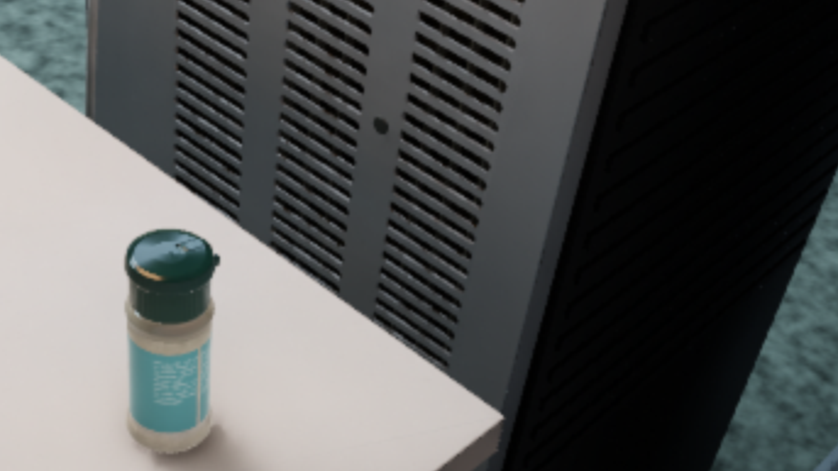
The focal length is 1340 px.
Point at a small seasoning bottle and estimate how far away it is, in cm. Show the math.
Location: (174, 399)
Opposite edges: (127, 340), (212, 340)
Size in pixels = 212 - 127 = 85 px
Actual size: about 3.5 cm
Distance = focal length * actual size / size in pixels = 1340 * 3.5 / 85 = 55.2 cm
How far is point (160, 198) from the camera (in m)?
0.73
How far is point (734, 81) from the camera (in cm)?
90.0
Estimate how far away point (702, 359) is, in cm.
124.9
